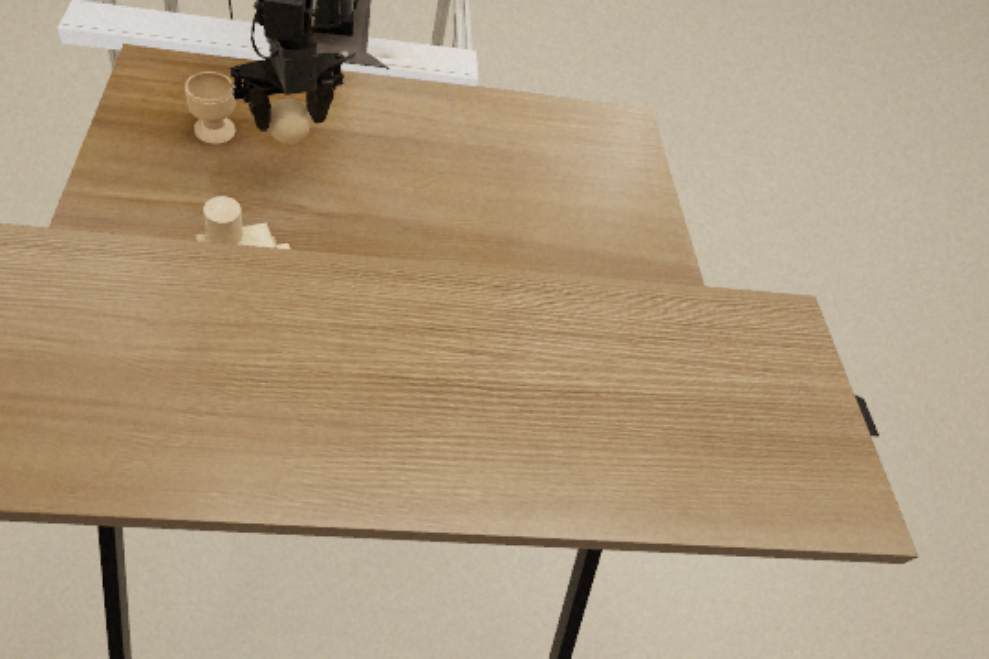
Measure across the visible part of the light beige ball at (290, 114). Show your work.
True size ≈ 4.0 cm
Edge pixels: (286, 142), (293, 99)
Apparent size = √((293 − 286)² + (142 − 99)²) = 44 px
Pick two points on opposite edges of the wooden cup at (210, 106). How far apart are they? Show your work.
True size ≈ 7.1 cm
Edge pixels: (206, 71), (215, 144)
Apparent size = √((215 − 206)² + (144 − 71)²) = 74 px
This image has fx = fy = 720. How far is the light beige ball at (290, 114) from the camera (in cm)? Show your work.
Distance = focal length × true size ÷ apparent size = 720 × 4.0 ÷ 44 = 65.5 cm
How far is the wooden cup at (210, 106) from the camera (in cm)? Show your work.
Distance = focal length × true size ÷ apparent size = 720 × 7.1 ÷ 74 = 69.1 cm
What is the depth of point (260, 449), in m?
0.422
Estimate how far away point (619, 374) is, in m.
0.488
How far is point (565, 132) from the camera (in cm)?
84.1
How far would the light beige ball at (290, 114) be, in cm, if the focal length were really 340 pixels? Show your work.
Distance = focal length × true size ÷ apparent size = 340 × 4.0 ÷ 44 = 30.9 cm
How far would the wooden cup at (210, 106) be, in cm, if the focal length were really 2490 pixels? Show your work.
Distance = focal length × true size ÷ apparent size = 2490 × 7.1 ÷ 74 = 238.9 cm
